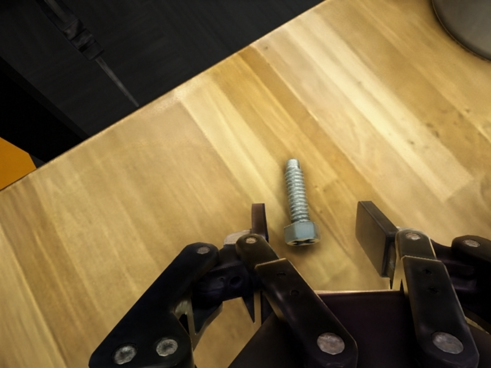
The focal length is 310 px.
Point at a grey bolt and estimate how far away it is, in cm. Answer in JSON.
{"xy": [300, 218], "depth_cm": 17.6}
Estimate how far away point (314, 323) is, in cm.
7.6
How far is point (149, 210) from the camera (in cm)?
19.2
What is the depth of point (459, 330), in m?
0.07
